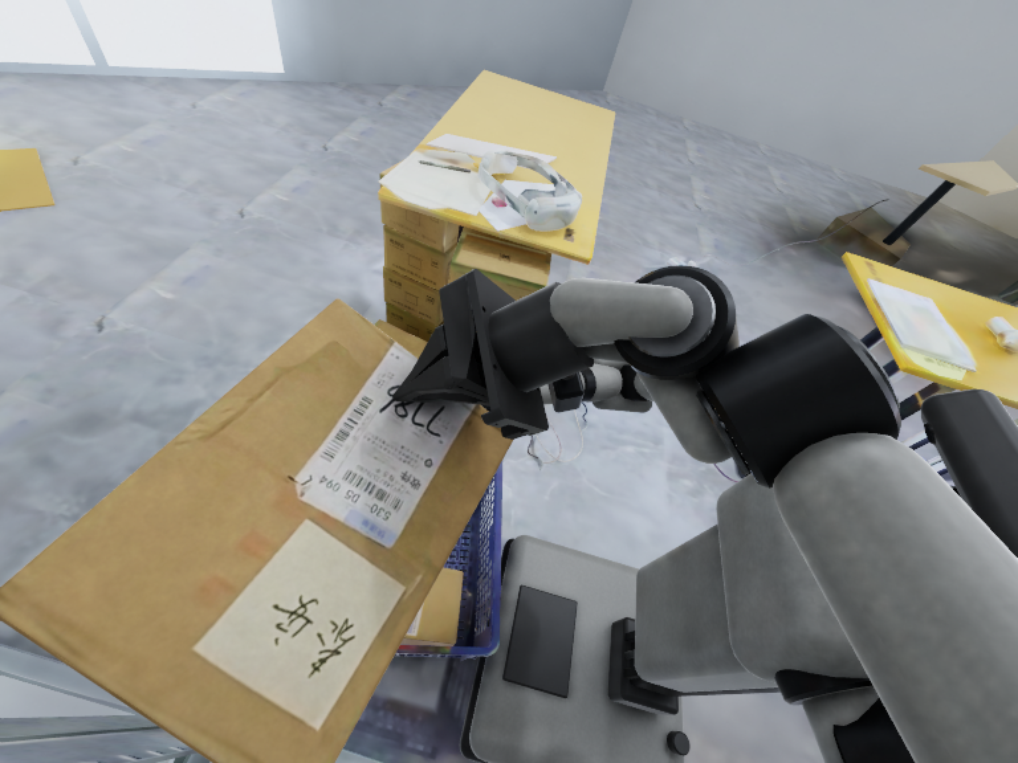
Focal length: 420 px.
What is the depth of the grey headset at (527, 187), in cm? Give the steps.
Real span: about 14.1 cm
Endpoints: (510, 206), (549, 165)
Apparent span = sqrt((549 - 510)^2 + (206 - 165)^2) = 57 px
Distance from the camera = focal length * real span / apparent span = 420 * 14.1 / 57 = 103.9 cm
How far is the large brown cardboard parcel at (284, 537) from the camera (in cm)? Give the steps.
Real span: about 18.5 cm
Endpoints: (157, 451), (411, 622)
Apparent span = sqrt((411 - 157)^2 + (622 - 451)^2) = 306 px
Distance from the camera = focal length * real span / apparent span = 420 * 18.5 / 306 = 25.4 cm
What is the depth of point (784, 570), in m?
0.38
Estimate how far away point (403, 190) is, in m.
1.04
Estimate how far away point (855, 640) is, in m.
0.15
